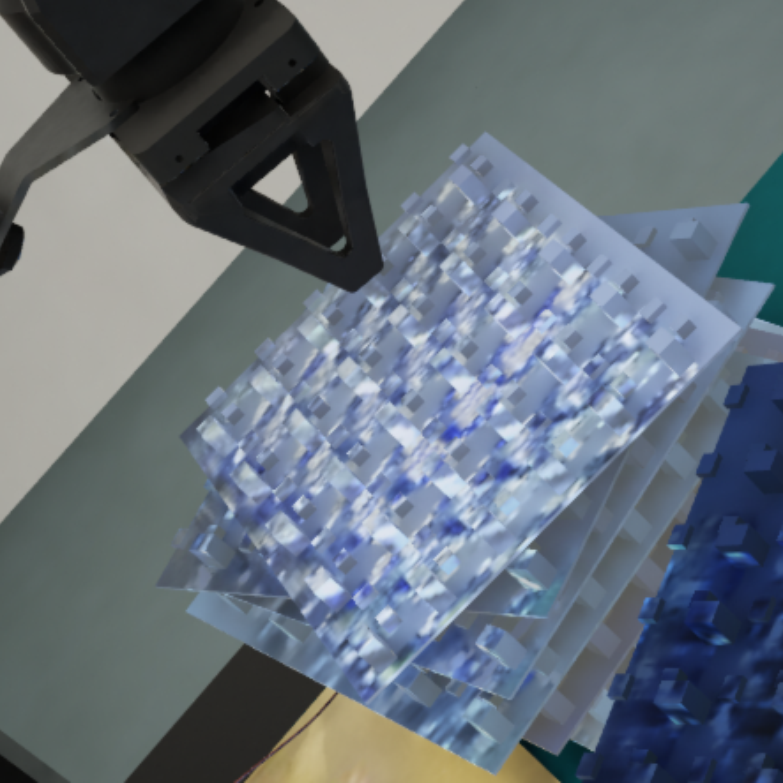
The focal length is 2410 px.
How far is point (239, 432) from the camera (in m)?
0.84
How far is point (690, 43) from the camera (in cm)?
240.3
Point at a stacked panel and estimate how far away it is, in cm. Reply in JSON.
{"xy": [363, 463], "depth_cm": 77.6}
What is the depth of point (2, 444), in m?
2.63
